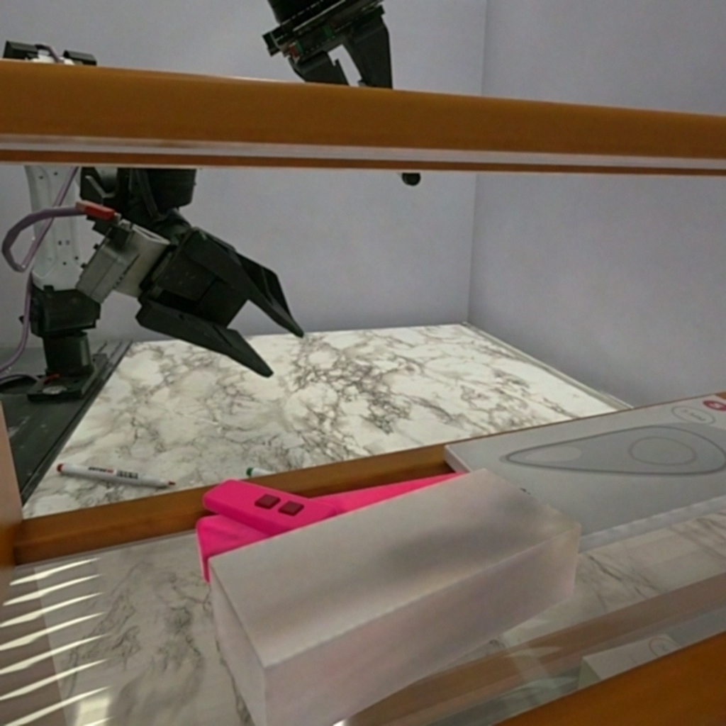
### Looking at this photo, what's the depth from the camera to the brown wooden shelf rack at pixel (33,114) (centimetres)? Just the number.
8.3

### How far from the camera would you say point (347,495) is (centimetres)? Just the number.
20.6

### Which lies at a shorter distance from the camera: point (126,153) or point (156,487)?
point (126,153)

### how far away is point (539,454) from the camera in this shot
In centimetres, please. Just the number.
23.5

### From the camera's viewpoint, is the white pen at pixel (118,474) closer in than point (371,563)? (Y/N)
N

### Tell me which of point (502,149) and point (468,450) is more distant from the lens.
point (468,450)

